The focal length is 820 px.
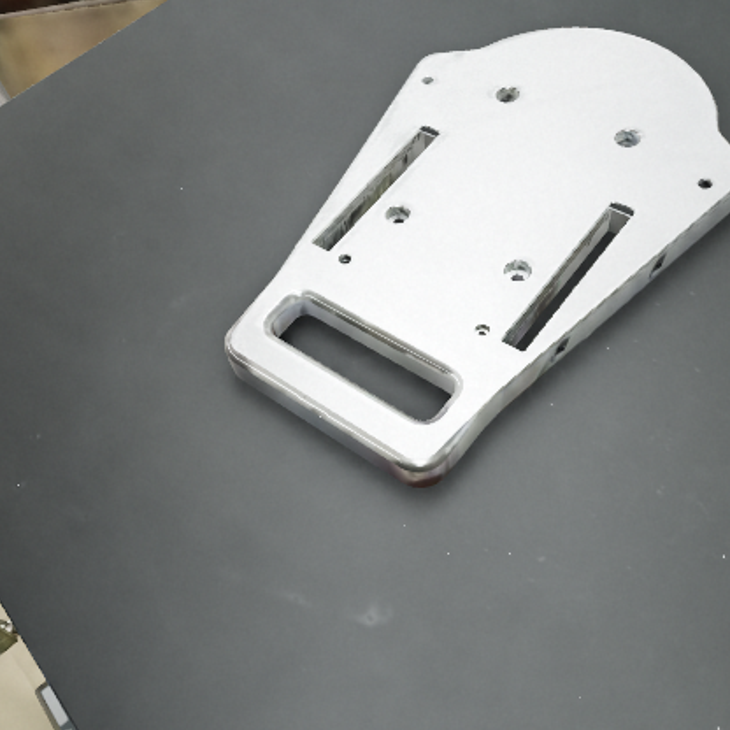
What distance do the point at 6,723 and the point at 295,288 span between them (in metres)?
0.956

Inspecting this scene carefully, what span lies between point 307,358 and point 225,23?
0.301 metres

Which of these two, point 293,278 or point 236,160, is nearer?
point 293,278

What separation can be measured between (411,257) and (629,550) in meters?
0.169

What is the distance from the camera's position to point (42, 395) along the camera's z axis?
412mm

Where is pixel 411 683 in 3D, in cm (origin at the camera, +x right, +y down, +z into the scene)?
(1.8, 12.4, 31.4)

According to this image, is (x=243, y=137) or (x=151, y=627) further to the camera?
(x=243, y=137)

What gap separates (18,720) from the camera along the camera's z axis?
1061 mm

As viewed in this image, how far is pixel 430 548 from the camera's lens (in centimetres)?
34.4

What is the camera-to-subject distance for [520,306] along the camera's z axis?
38.3 cm

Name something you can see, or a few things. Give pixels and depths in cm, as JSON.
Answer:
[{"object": "silver metal plate", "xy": [457, 146], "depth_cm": 44.5}]

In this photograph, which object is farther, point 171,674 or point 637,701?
point 171,674

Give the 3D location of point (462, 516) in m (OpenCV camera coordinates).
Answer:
(0.041, 0.065, 0.350)

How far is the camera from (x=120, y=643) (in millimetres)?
335

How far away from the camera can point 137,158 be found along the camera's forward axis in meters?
0.503

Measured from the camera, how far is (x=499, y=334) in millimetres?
376

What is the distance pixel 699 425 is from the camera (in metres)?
0.362

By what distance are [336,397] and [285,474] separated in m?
0.043
